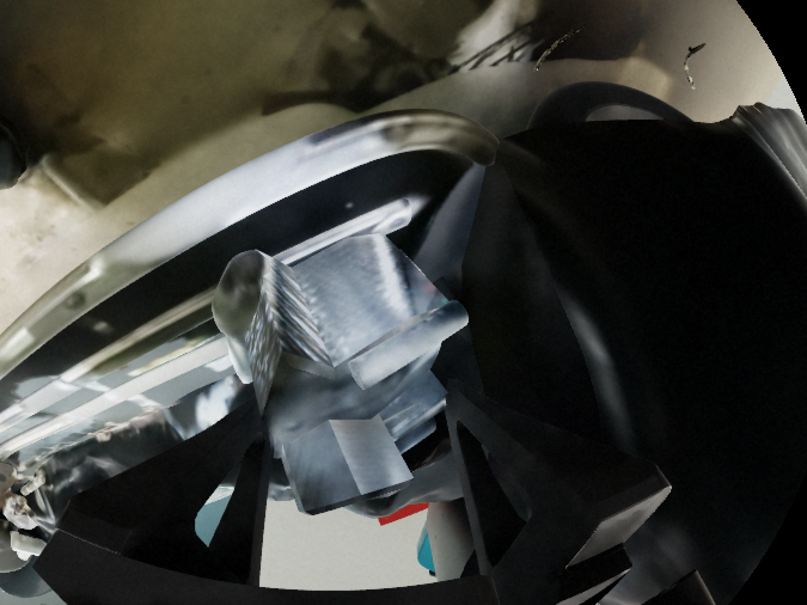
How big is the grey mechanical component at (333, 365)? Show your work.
True size ≈ 5.8 cm
Edge pixels: (257, 399), (464, 309)
Apparent size = √((464 - 257)² + (399 - 309)²) = 226 px
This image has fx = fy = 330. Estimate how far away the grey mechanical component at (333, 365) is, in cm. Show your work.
Distance = focal length · true size / apparent size = 330 · 5.8 / 226 = 8.5 cm
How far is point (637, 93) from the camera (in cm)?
33.4
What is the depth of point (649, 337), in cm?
6.4
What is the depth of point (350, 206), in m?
0.13
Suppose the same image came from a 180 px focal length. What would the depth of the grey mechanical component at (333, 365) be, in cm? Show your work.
Distance = focal length · true size / apparent size = 180 · 5.8 / 226 = 4.6 cm
